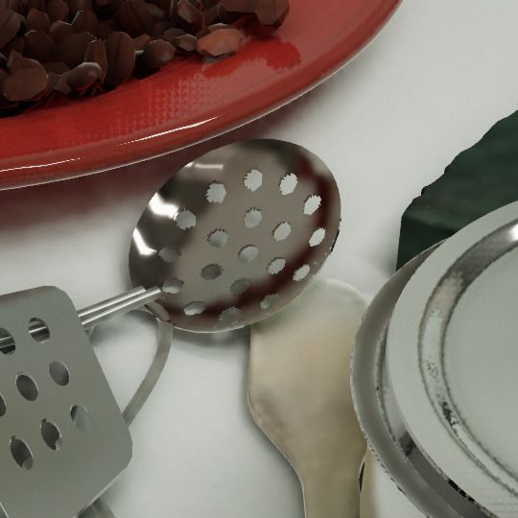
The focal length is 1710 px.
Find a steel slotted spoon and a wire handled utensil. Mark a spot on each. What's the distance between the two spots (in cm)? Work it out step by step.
Steel slotted spoon: pixel (191, 268), depth: about 34.9 cm
Wire handled utensil: pixel (44, 485), depth: about 29.0 cm
Gap across the image: about 4.5 cm
Depth gap = 34.9 - 29.0 = 5.9 cm
Distance = sqrt(gap across the image^2 + depth gap^2) = sqrt(4.5^2 + 5.9^2) = 7.4 cm
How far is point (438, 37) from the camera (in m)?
0.43
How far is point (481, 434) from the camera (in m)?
0.26
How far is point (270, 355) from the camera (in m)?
0.33
